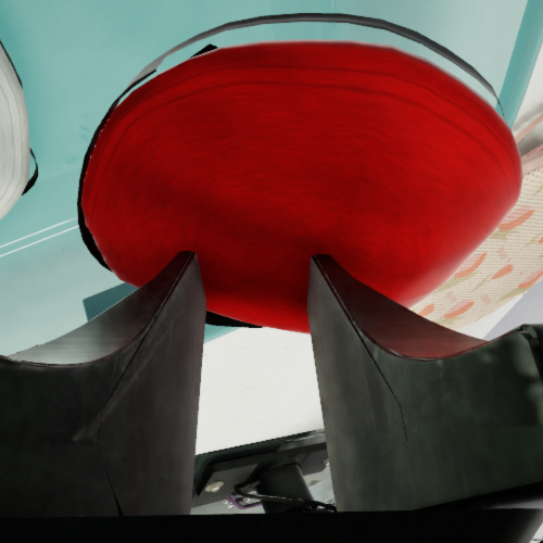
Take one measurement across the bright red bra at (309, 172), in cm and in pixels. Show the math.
Physical size ≈ 10.4 cm
Edge pixels: (86, 151), (521, 192)
Size in pixels = sqrt((521 - 86)^2 + (192 - 151)^2) = 437 px
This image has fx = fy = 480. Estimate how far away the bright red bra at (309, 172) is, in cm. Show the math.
Depth = focal length * physical size / size in pixels = 480 * 10.4 / 437 = 11.4 cm
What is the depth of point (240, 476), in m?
0.585
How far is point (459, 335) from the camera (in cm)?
7.2
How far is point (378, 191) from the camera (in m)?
0.108
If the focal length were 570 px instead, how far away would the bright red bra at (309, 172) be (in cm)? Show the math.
Depth = focal length * physical size / size in pixels = 570 * 10.4 / 437 = 13.6 cm
